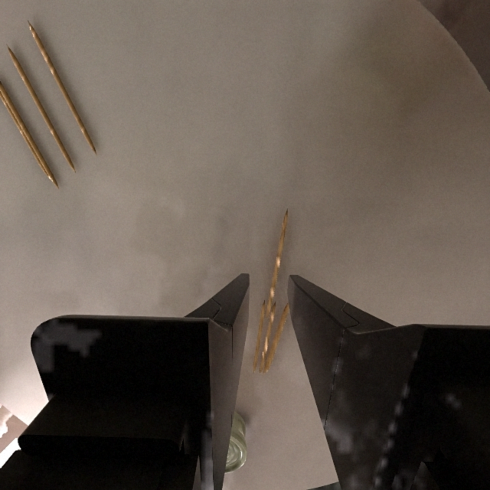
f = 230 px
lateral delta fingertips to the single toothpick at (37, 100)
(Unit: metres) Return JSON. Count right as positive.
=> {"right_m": -0.117}
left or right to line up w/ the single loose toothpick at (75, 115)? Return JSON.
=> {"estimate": "left"}
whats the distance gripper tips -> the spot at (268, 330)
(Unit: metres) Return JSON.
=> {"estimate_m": 0.058}
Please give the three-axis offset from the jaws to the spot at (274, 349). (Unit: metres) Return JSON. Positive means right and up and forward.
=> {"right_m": 0.008, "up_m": -0.063, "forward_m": 0.027}
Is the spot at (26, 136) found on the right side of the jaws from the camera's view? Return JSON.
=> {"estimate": false}
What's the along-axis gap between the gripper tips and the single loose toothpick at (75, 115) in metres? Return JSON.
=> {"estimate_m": 0.034}
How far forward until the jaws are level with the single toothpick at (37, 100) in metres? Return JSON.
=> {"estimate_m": 0.036}
